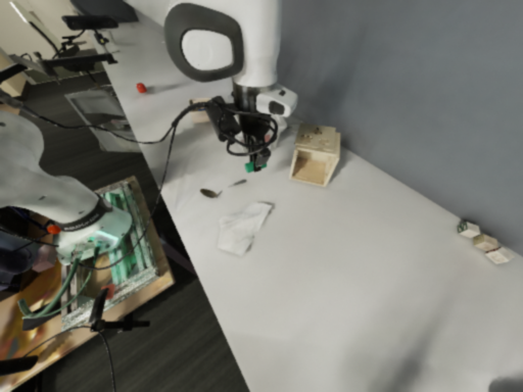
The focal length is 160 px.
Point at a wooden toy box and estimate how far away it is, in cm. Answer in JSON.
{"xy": [307, 163], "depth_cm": 67.9}
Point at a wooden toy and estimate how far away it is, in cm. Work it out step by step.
Pixel: (307, 128)
Endpoints: (297, 133), (335, 139)
Size in the image = √((335 − 297)² + (139 − 133)²) = 38 px
Physical size ≈ 12.7 cm
Depth = focal length × physical size ÷ size in the image = 160 × 12.7 ÷ 38 = 53.5 cm
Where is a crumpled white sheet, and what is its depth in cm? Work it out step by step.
Pixel: (231, 230)
Endpoints: (225, 250), (251, 202)
Size in the image = √((251 − 225)² + (250 − 202)²) = 55 px
Physical size ≈ 18.0 cm
Depth = focal length × physical size ÷ size in the image = 160 × 18.0 ÷ 55 = 52.4 cm
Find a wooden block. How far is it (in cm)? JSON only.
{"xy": [479, 242], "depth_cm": 47.1}
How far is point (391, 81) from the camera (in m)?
0.511
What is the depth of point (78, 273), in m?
0.532
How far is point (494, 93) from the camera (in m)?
0.376
